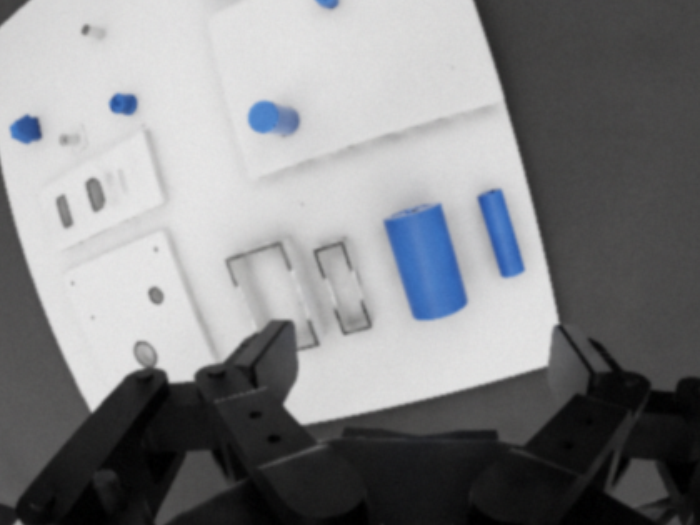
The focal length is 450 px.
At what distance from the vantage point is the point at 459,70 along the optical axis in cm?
22.2

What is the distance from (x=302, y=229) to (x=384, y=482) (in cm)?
21.2

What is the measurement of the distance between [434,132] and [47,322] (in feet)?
1.156

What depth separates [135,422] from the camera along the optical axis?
87mm

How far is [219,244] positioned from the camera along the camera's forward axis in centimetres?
28.3

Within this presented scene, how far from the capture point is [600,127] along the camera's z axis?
0.760 feet

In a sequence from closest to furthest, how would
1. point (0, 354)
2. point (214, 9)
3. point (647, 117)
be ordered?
point (647, 117) < point (214, 9) < point (0, 354)

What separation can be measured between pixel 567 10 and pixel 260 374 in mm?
256

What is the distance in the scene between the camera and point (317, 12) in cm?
22.6

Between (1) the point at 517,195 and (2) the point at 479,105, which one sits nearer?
(2) the point at 479,105

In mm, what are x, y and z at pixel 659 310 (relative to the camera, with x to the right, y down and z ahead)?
(204, 34, 250)

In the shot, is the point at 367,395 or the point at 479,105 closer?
the point at 479,105

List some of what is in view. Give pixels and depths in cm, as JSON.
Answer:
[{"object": "large blue cylinder", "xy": [417, 225], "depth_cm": 22.6}, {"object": "blue short cylinder", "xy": [279, 115], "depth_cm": 21.0}, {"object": "thin blue rod", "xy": [512, 257], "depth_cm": 24.0}]

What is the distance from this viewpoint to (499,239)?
0.239 metres

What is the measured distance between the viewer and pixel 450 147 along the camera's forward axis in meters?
0.245

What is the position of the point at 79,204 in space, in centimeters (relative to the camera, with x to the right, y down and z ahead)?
(-19.7, -4.0, 28.7)

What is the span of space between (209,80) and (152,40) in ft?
0.185

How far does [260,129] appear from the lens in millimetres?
211
